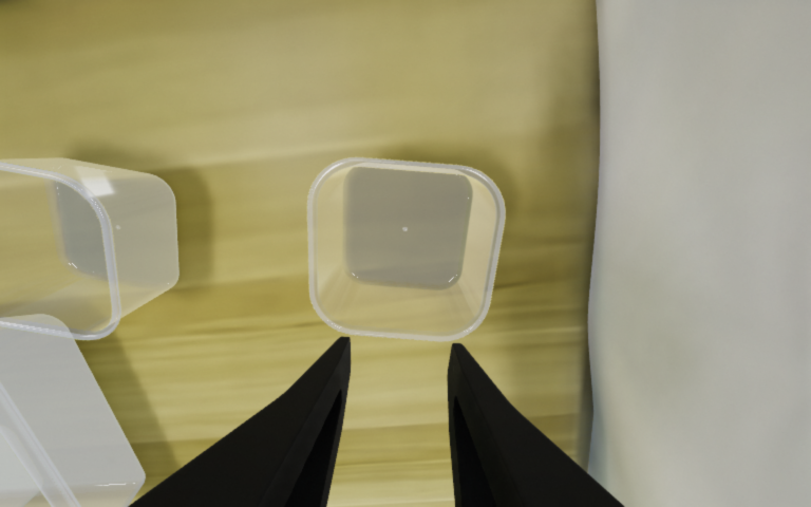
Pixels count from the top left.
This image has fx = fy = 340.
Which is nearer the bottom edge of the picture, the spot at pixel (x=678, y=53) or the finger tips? The finger tips are closer to the bottom edge than the spot at pixel (x=678, y=53).
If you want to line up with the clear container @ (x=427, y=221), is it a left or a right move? Right, as far as I can tell.
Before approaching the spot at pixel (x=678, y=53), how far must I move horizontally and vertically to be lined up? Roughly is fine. 0.11 metres to the right and 0.08 metres up, then it's aligned.
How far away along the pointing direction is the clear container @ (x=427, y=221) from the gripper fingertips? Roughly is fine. About 0.12 metres, forward only.
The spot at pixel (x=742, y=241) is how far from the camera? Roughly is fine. About 0.13 metres from the camera.
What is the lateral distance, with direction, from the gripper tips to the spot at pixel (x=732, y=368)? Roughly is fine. 0.13 metres to the right.
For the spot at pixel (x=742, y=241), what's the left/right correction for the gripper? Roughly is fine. 0.12 metres to the right, roughly.
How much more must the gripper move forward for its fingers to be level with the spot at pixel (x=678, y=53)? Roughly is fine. 0.08 metres from the fingertips.
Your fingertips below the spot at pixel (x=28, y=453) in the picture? No.
